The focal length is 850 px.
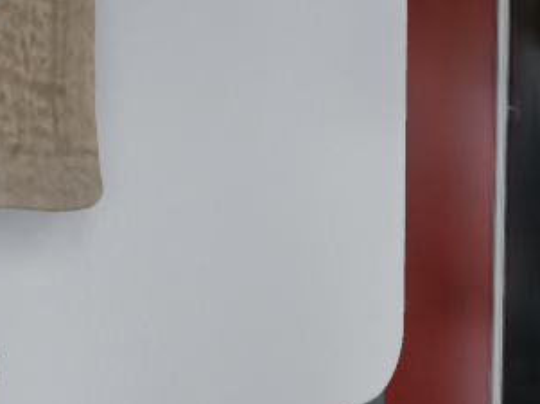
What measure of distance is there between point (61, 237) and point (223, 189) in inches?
3.46

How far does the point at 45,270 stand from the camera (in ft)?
0.943

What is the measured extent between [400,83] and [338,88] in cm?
7.2

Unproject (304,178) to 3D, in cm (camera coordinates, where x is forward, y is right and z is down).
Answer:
(41.3, 1.7, -1.1)

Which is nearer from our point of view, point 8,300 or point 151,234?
point 8,300

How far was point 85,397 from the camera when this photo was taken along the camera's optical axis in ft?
0.995

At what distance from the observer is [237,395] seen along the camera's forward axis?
37.5 cm

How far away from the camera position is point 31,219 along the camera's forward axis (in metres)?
0.282

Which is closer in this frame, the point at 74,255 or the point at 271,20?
the point at 74,255

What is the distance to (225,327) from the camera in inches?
14.42

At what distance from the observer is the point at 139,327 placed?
0.324 meters

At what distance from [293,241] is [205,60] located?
0.336ft

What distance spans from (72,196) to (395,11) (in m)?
0.274

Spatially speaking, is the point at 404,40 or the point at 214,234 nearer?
the point at 214,234

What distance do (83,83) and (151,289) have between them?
8.7 centimetres

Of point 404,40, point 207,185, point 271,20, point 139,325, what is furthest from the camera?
point 404,40

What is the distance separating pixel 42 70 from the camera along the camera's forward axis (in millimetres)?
271

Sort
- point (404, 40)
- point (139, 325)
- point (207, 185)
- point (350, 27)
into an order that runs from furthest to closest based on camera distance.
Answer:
1. point (404, 40)
2. point (350, 27)
3. point (207, 185)
4. point (139, 325)

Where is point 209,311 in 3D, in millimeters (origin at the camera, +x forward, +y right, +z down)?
(357, -25, 46)

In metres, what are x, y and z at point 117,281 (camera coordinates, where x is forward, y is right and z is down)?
(0.314, -0.055, 0.029)

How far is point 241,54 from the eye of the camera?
37.0cm

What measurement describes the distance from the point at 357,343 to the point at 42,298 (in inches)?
8.60

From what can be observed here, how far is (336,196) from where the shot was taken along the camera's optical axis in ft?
1.438
